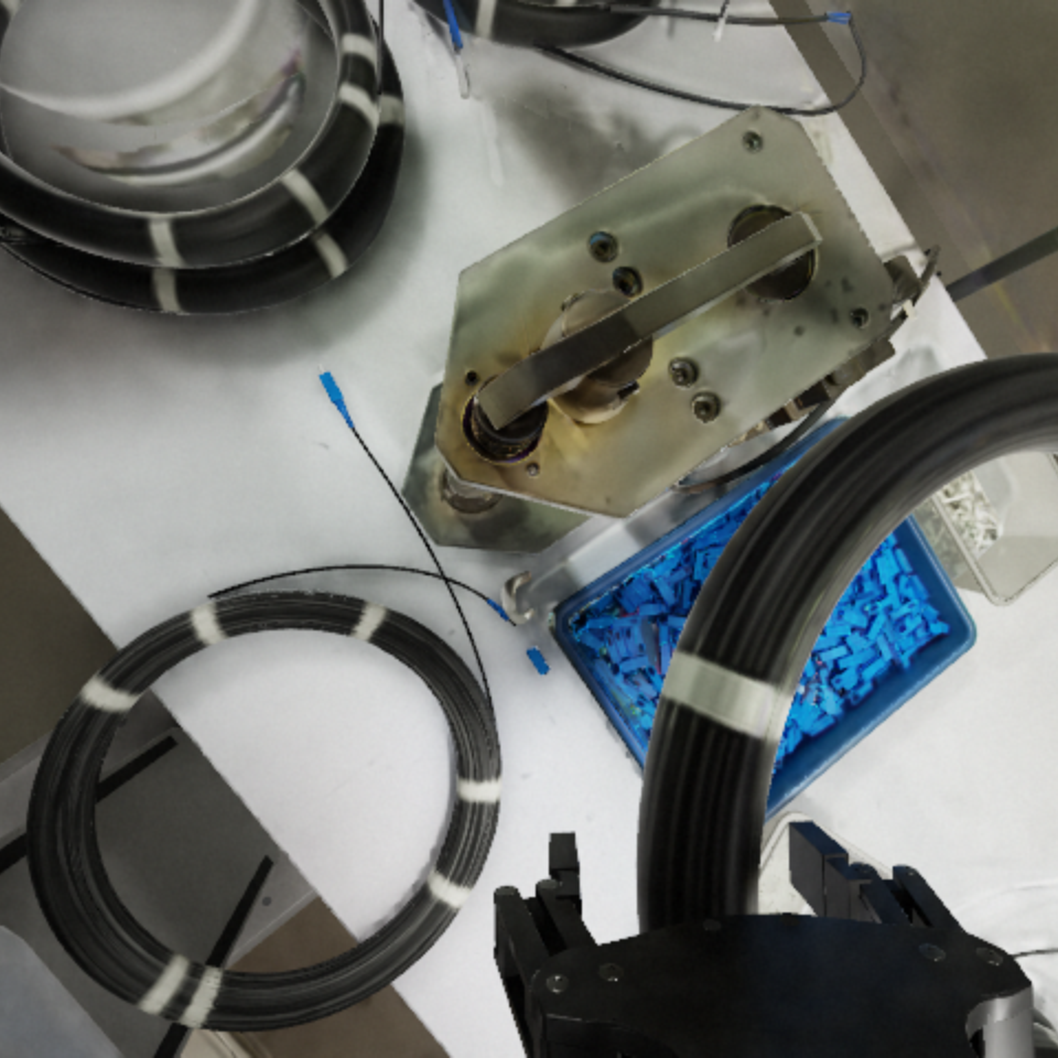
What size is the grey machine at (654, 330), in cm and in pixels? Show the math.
True span: about 33.4 cm
Edge pixels: (405, 472), (854, 217)
Span in the image = sqrt((854 - 405)^2 + (472 - 217)^2) = 516 px
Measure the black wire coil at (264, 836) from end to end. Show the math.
True span: about 29.5 cm
Edge pixels: (264, 590), (264, 1030)
Span in the image = 1030 - 590 = 440 px
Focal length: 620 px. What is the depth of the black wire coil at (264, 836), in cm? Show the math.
Distance from the camera = focal length * true span / span in the image = 620 * 29.5 / 440 = 41.6 cm
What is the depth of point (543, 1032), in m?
0.101
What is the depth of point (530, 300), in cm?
28.5
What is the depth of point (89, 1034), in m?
0.227
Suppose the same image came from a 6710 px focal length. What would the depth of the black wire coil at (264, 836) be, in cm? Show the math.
Distance from the camera = focal length * true span / span in the image = 6710 * 29.5 / 440 = 449.9 cm
